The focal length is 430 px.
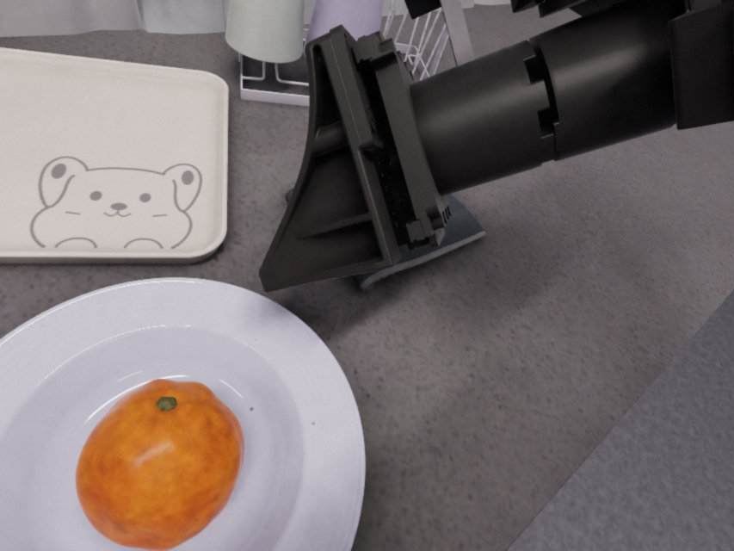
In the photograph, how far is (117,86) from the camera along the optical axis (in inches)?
17.05

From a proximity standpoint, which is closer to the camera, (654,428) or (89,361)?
(89,361)

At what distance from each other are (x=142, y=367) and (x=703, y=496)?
1.546 metres

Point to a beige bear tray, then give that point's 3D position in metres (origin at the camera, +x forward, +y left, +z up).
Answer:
(151,145), at (0.394, 0.202, 0.121)

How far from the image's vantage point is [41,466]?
0.744 ft

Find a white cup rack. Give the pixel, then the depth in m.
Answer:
(412,51), 0.636 m

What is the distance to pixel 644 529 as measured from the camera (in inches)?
44.12

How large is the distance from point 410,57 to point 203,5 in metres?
0.290

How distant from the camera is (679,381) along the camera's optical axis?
1.446 metres

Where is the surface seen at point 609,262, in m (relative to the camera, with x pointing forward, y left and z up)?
(0.459, -0.257, 0.014)

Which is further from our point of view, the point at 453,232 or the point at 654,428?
the point at 654,428

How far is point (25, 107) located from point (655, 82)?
0.486 m

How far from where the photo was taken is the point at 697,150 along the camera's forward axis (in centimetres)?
67.0

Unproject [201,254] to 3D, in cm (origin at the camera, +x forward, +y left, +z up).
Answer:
(32.4, 12.7, 1.6)

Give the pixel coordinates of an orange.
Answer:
(158, 468)

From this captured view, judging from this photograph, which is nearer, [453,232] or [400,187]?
[400,187]

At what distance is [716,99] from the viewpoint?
140 mm

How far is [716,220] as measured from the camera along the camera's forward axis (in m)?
0.559

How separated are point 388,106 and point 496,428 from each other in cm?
24.3

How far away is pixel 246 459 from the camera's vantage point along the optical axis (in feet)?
0.848
